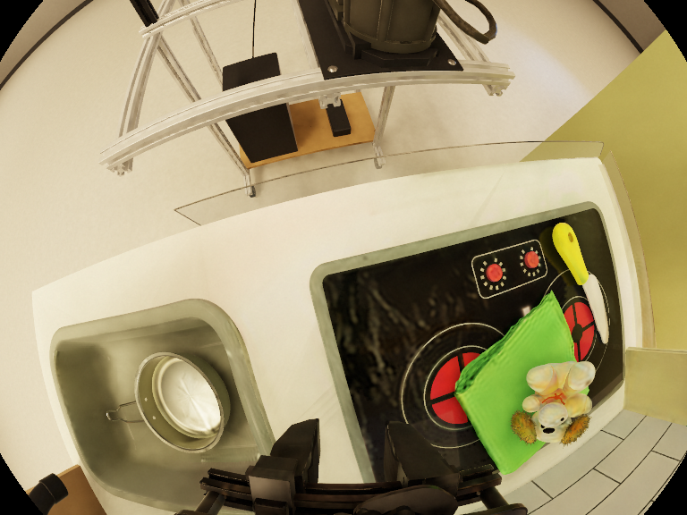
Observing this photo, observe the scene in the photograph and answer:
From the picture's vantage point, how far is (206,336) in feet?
0.719

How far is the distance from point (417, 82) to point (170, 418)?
42.0 centimetres

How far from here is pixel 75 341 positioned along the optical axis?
168 millimetres

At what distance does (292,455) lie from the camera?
0.254ft

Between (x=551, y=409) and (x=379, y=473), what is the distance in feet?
0.398

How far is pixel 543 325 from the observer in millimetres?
153

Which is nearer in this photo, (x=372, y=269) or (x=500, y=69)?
(x=372, y=269)

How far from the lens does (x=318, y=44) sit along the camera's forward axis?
20.7 cm

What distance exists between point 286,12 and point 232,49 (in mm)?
408

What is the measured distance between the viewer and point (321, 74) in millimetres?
209

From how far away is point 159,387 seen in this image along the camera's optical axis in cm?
21.1

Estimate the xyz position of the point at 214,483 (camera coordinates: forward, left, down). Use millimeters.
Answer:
(60, 42, 74)

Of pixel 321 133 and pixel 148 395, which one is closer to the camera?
pixel 148 395

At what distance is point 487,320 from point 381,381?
8.1 centimetres

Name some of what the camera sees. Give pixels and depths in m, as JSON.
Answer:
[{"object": "silver pan", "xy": [189, 401], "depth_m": 0.210}, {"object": "yellow handled toy knife", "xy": [589, 284], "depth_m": 0.161}]

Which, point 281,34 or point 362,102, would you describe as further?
point 281,34

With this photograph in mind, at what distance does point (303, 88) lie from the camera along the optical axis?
0.679 ft

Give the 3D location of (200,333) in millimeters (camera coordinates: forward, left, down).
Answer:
(217, 129, 69)
